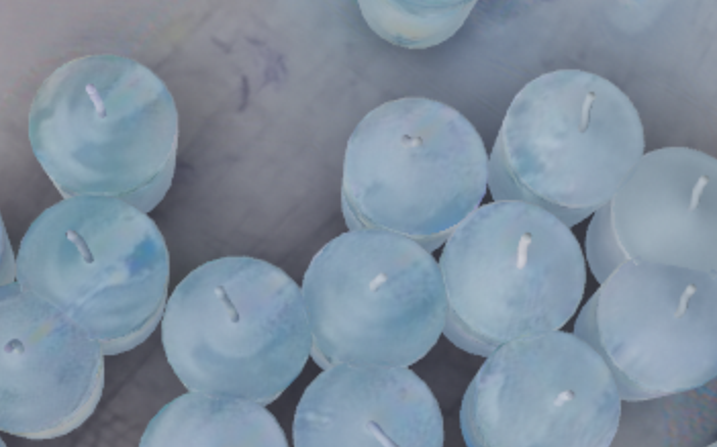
If I'm looking through this camera, how far away is the point at x=701, y=282?
Answer: around 390 mm
What's the distance to the point at x=105, y=105 from the camera position?
Answer: around 382 mm
Along the viewing direction, how far away is the pale blue candle at pixel x=581, y=164?
Answer: around 392 mm
Where along the depth axis is the point at x=577, y=252, counting from the camera?
Answer: around 390 mm
What's the depth to the point at x=593, y=252?
Answer: around 420 mm
Distance of the point at x=213, y=368 from the lens?
Answer: around 372 mm
Length of the straight line joining the point at x=405, y=260 and the pale blue candle at pixel x=581, y=164?
Answer: around 53 mm
